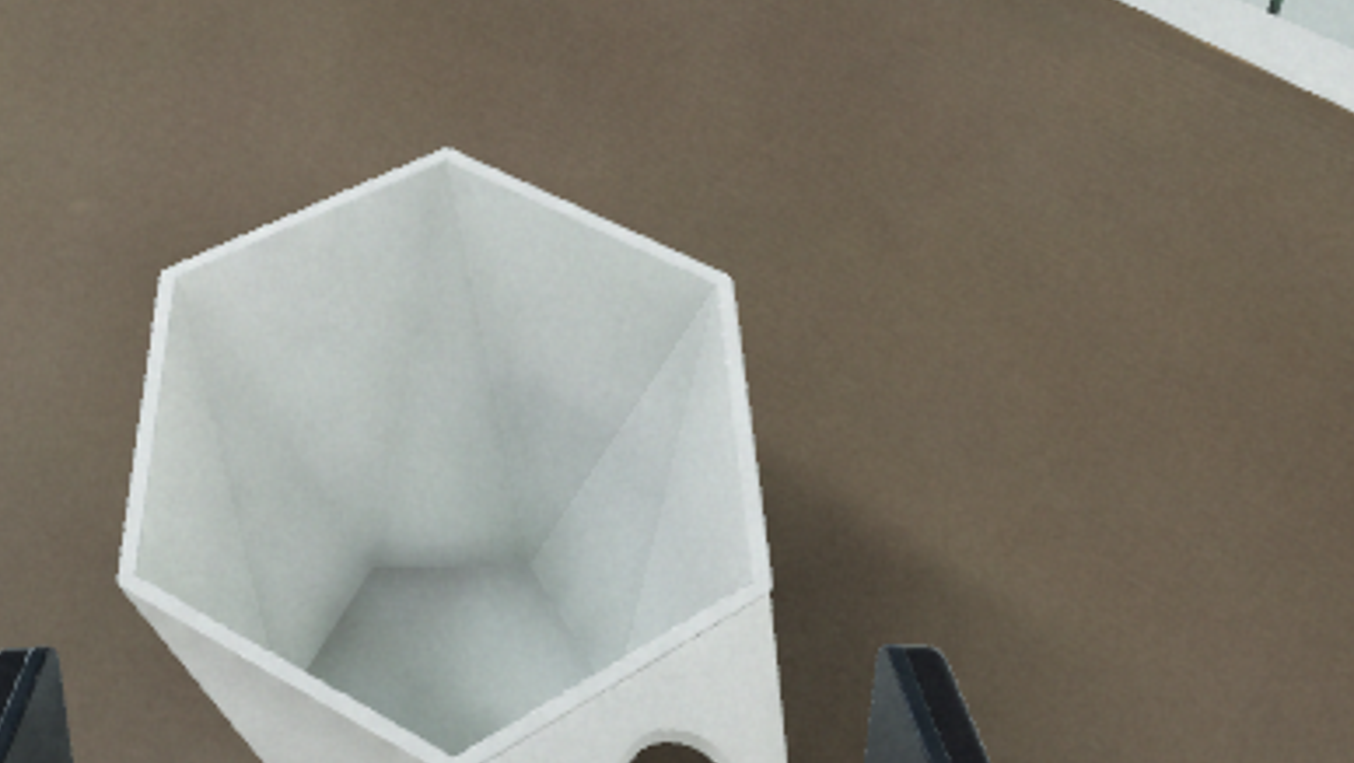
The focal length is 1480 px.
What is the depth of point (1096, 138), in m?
0.352
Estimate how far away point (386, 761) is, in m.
0.169
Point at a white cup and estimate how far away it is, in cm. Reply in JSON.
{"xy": [379, 586], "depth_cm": 28.0}
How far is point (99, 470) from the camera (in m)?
0.299
